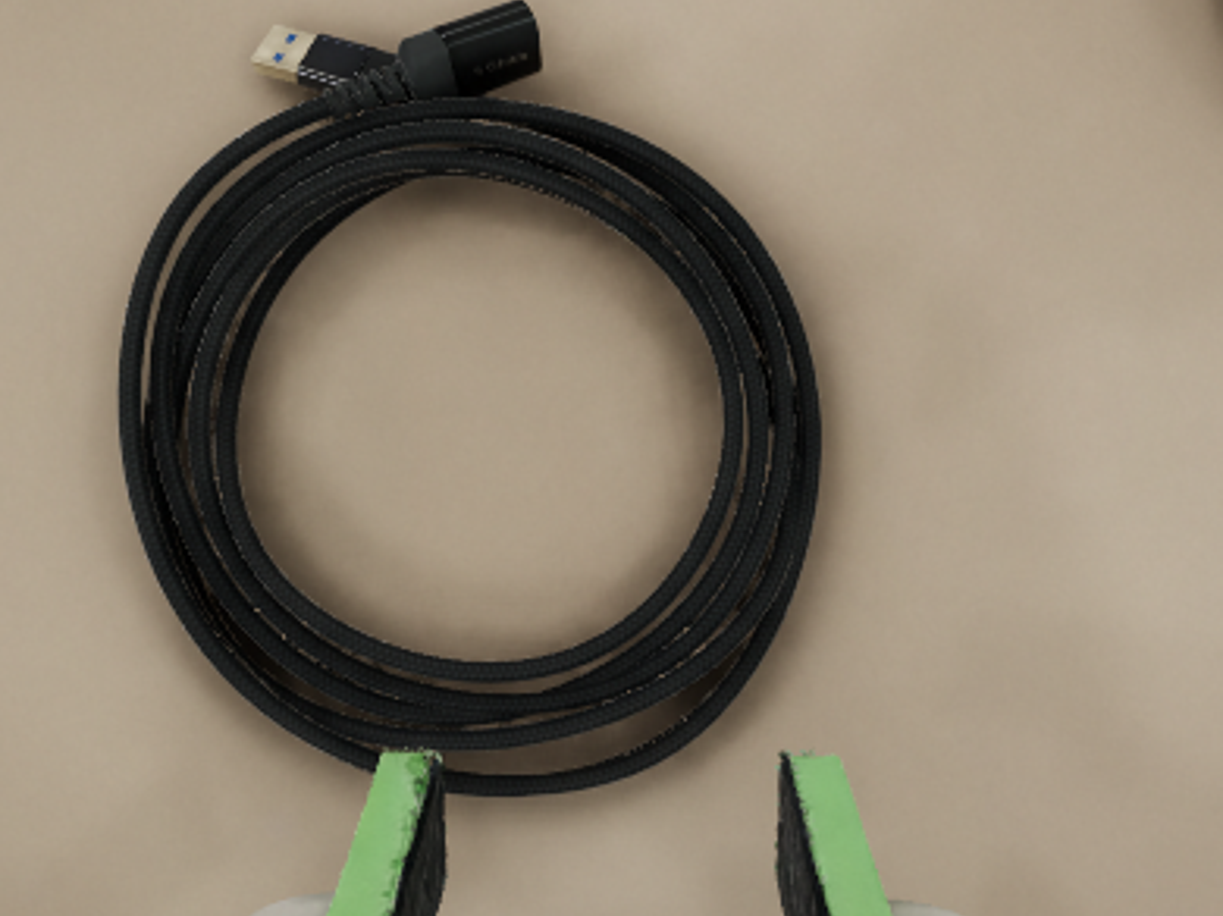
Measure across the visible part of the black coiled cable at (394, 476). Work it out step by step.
True size ≈ 15.1 cm
Endpoints: (213, 664), (692, 169)
Size in pixels = √((692 - 213)² + (664 - 169)²) = 689 px
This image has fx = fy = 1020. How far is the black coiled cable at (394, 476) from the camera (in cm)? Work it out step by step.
Distance = focal length · true size / size in pixels = 1020 · 15.1 / 689 = 22.4 cm
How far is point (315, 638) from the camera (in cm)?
21.9
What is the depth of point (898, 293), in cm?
23.9
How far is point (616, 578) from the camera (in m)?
0.23
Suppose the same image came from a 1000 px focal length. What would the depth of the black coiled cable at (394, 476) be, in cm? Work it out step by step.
Distance = focal length · true size / size in pixels = 1000 · 15.1 / 689 = 21.9 cm
